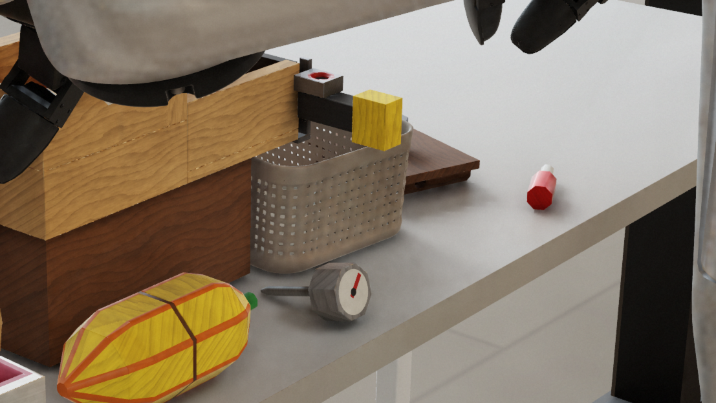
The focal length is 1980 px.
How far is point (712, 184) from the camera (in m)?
0.674
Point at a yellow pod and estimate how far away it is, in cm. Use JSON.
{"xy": [223, 308], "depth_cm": 87.3}
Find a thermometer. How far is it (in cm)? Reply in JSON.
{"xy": [334, 292], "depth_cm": 93.6}
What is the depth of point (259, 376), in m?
0.898
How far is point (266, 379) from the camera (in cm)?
89.6
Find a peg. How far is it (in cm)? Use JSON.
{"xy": [538, 195], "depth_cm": 110.0}
